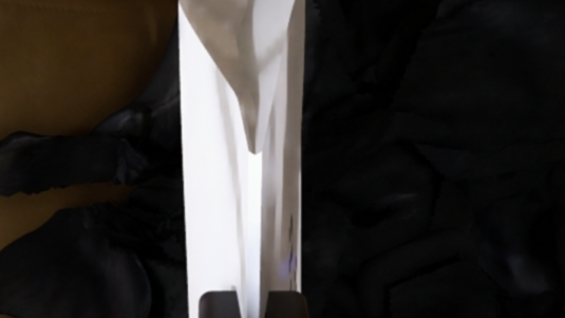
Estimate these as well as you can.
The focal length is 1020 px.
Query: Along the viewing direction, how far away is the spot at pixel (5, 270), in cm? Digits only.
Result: 48.1
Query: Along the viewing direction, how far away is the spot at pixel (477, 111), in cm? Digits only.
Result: 50.0
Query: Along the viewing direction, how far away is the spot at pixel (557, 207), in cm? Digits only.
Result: 52.4
